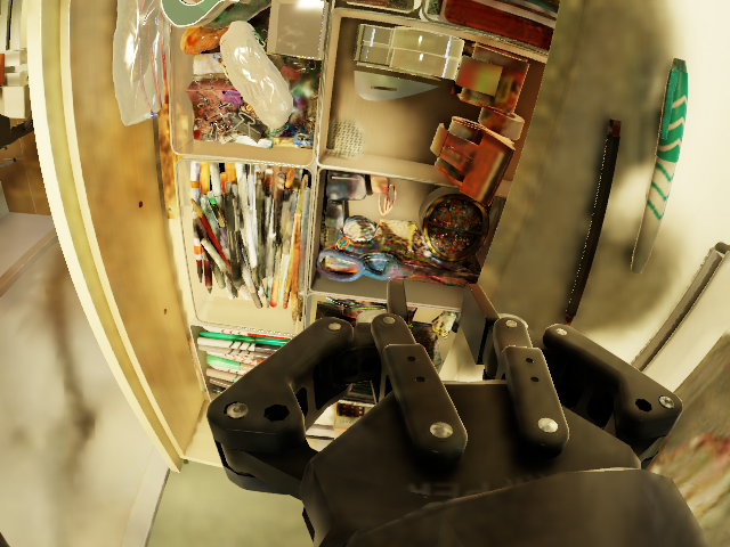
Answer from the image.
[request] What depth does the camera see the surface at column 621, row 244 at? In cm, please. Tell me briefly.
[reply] I'd estimate 20.7 centimetres.
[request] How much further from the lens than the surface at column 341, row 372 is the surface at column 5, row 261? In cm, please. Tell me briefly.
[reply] 80.2 centimetres more distance.
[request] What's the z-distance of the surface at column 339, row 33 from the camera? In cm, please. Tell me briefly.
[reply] The surface at column 339, row 33 sits about 30.5 centimetres away.
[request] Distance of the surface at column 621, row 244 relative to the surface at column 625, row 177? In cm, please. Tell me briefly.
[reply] Somewhere around 5.0 centimetres.
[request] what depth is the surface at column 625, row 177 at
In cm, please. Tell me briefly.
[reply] The depth is 18.0 centimetres.
